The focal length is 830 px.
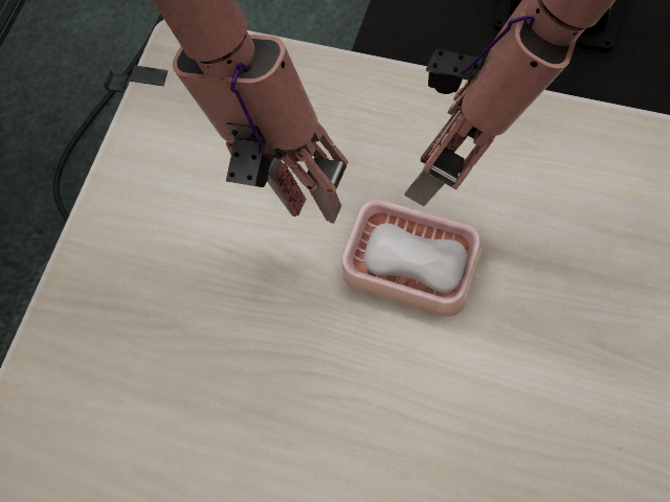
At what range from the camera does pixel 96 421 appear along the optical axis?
30.81 inches

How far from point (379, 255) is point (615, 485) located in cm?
28.5

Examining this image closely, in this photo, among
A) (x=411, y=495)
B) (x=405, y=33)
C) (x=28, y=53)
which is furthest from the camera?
(x=28, y=53)

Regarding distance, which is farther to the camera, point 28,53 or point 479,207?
point 28,53

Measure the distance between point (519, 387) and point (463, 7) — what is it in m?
0.718

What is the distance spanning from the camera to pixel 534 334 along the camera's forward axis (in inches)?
30.33

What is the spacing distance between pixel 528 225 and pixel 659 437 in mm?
226

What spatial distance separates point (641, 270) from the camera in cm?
78.2

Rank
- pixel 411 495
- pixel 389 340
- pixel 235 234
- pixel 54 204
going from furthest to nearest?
1. pixel 54 204
2. pixel 235 234
3. pixel 389 340
4. pixel 411 495

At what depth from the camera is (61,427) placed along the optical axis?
0.784 metres

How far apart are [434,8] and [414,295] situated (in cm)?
66.3

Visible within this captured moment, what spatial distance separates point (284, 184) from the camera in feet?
2.389

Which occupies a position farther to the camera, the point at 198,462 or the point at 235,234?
the point at 235,234

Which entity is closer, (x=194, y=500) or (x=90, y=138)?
(x=194, y=500)

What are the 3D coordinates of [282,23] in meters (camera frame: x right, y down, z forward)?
(-0.107, -0.461, 1.688)

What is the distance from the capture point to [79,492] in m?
0.760

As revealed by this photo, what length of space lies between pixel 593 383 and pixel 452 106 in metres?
0.279

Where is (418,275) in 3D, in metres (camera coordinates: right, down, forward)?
(0.076, 0.022, 0.759)

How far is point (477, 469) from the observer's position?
73.1 cm

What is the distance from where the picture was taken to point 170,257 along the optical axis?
2.748 feet

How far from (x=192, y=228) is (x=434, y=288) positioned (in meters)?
0.259

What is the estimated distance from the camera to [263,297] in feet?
2.662

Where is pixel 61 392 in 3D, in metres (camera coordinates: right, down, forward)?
(-0.262, 0.136, 0.797)
